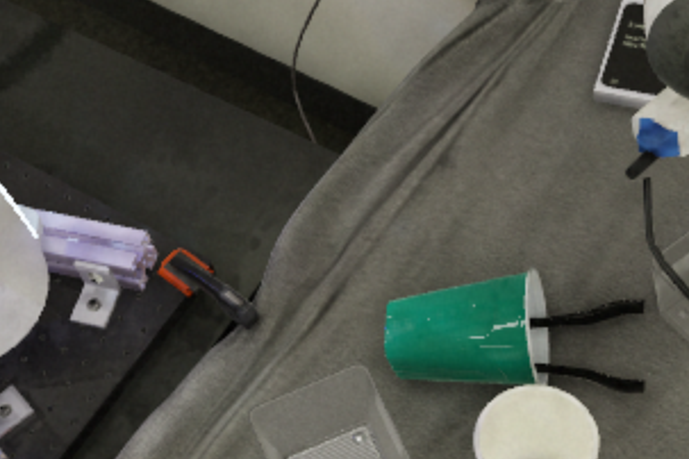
**camera to the green cup at (505, 341) distance pls
No need to be exact.**
approx. 102 centimeters

**What is the longest measurement of the green cup at (505, 341)? No need to be exact.**
approx. 12 centimeters

**For the green cup at (505, 341), is its width over 3 centimeters? (Y/N)**
Y

**How far would I have to move to get from the empty clear square tray at (289, 426) to the green cup at (505, 341) in a straight line? No need to be exact.**
approx. 18 centimeters

**Let me know the depth of the empty clear square tray at (289, 426). No need to be exact.**
approx. 106 centimeters

